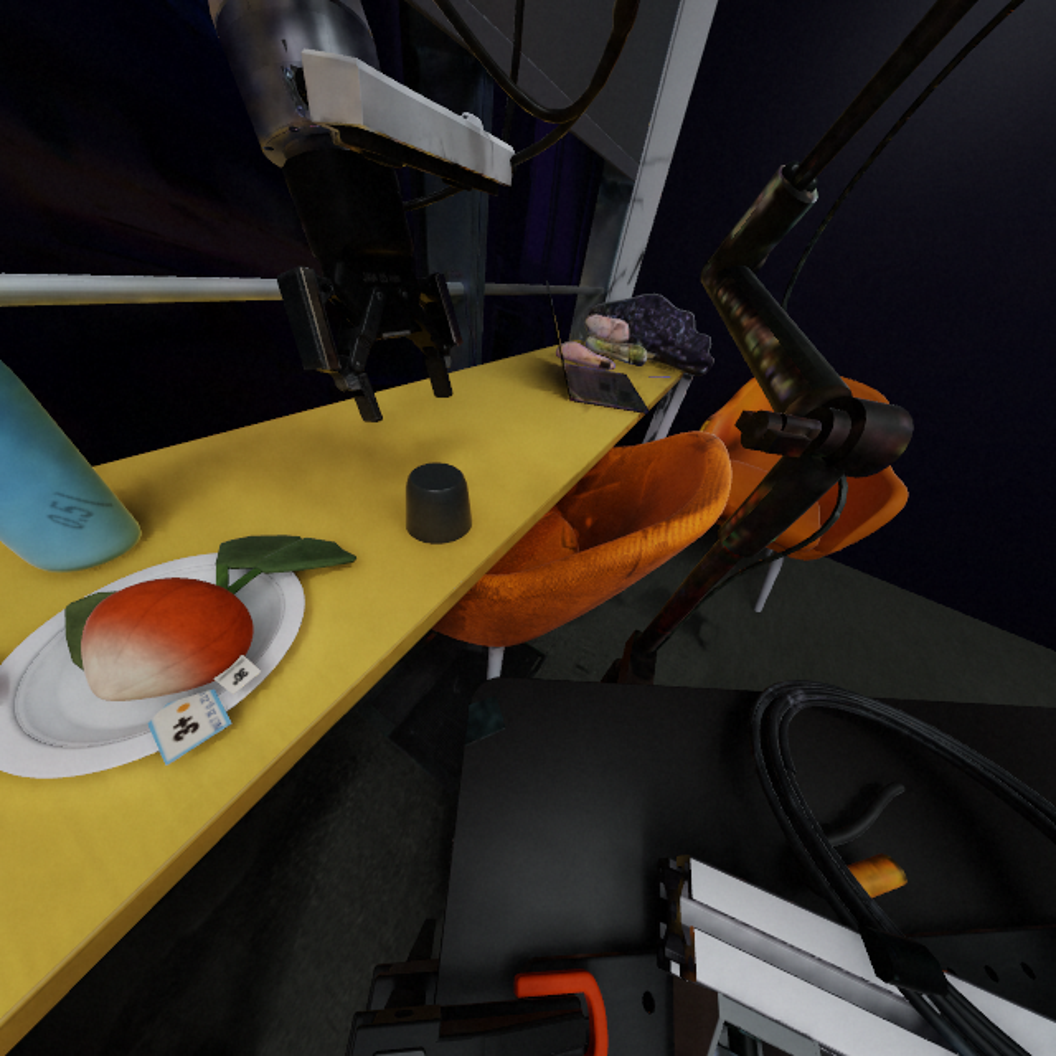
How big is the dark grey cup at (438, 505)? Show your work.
Actual span ≈ 9.5 cm
Edges: (438, 462), (438, 544)
Apparent span = 544 - 462 = 82 px
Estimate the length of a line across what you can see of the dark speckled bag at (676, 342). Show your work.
Actual span ≈ 39.2 cm
Edges: (623, 300), (710, 369)
Apparent span = √((710 - 623)² + (369 - 300)²) = 111 px
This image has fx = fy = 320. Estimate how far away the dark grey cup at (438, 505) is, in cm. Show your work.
Distance = focal length × actual span / apparent span = 320 × 9.5 / 82 = 37.1 cm
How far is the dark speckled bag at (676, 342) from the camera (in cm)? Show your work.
Distance = focal length × actual span / apparent span = 320 × 39.2 / 111 = 113.0 cm
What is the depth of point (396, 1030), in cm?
12.0
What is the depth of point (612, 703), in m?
0.27
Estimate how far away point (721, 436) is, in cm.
139.4
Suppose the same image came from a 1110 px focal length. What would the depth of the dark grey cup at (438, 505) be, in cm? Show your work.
Distance = focal length × actual span / apparent span = 1110 × 9.5 / 82 = 128.6 cm
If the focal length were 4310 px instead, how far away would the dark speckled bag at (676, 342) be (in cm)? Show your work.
Distance = focal length × actual span / apparent span = 4310 × 39.2 / 111 = 1522.1 cm
